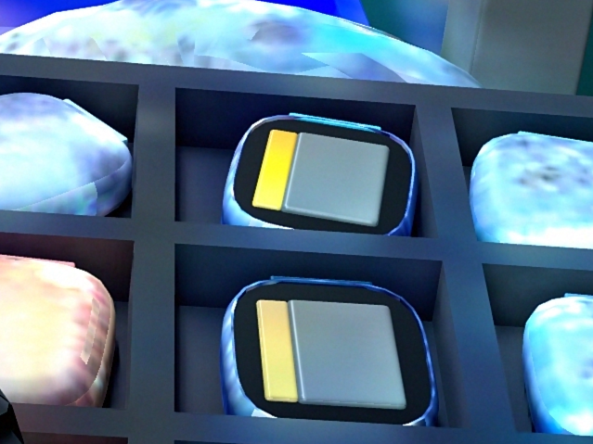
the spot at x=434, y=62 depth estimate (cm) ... 68.1
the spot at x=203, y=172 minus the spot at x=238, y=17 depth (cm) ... -12.0
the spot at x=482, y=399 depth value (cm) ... 47.5
